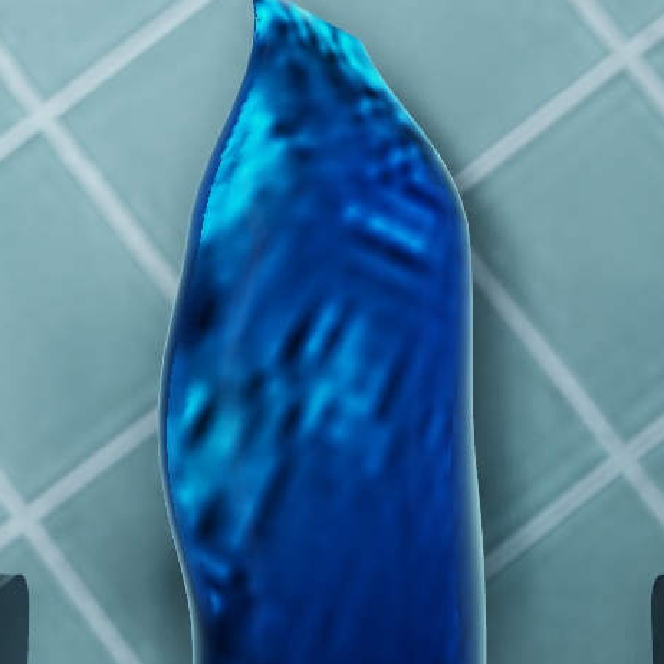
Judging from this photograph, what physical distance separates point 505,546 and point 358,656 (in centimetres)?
4.4

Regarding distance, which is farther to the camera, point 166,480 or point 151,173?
point 151,173

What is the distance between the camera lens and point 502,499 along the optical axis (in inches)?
5.53

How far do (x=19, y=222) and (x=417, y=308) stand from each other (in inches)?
2.70

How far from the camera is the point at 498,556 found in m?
0.14

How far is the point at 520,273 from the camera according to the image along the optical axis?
0.14 m

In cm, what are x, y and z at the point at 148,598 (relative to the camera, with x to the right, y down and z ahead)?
(-2.7, 4.0, 14.1)

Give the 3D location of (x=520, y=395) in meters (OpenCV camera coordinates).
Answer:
(0.028, 0.009, 0.140)

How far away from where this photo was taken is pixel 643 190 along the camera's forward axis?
5.52 inches

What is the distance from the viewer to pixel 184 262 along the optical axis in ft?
0.35

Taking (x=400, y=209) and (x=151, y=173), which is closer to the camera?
(x=400, y=209)

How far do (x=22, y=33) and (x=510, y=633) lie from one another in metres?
0.12

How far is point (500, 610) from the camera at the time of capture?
0.463ft

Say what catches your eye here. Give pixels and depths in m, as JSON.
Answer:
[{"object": "blue snack packet", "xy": [322, 273], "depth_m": 0.102}]

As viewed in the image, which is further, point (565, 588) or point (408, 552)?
point (565, 588)

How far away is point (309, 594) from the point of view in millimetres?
103

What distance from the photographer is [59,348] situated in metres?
0.14

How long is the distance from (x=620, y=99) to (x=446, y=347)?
0.06 metres
